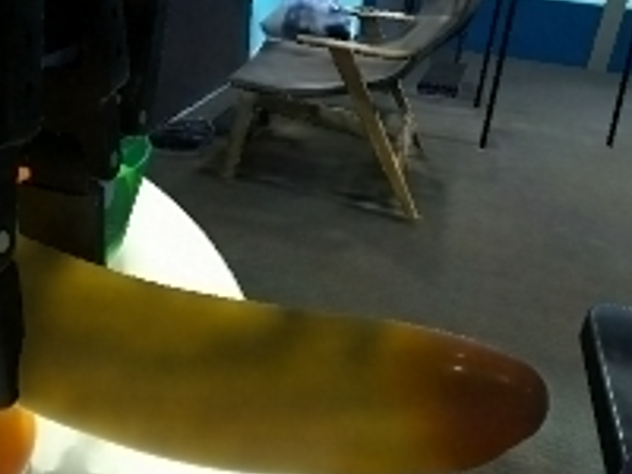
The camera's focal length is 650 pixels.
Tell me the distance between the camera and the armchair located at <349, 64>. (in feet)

6.6

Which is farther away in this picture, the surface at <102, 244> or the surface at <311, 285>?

surface at <311, 285>

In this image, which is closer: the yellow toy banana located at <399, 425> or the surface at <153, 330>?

yellow toy banana located at <399, 425>

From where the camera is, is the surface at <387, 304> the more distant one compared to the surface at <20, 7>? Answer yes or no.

Yes.

